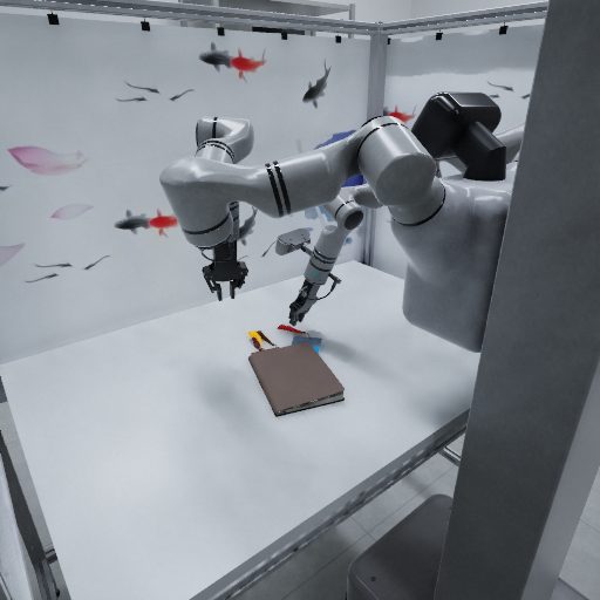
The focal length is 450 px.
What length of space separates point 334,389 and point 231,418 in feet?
0.689

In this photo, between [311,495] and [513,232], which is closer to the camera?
[513,232]

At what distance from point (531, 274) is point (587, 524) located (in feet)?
4.447

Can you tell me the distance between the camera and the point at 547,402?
63.9 centimetres

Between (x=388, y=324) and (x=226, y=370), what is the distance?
454mm

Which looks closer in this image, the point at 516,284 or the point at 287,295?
the point at 516,284

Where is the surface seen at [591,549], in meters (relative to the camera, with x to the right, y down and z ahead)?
(0.918, 0.785, 1.427)

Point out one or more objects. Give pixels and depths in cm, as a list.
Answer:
- brown journal (305, 375): 95.6 cm

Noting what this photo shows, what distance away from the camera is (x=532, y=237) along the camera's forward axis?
0.593 meters

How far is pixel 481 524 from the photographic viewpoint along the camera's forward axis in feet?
2.632

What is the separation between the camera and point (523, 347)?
0.646 meters

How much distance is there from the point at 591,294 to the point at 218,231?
1.540 feet

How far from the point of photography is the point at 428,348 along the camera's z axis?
109.1 centimetres

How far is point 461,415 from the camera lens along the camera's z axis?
0.875 m

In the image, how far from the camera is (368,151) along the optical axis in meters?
0.566

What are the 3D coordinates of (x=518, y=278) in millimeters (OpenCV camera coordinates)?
(301, -30, 623)

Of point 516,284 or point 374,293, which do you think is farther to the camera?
point 374,293

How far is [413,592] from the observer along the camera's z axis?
1.026 meters
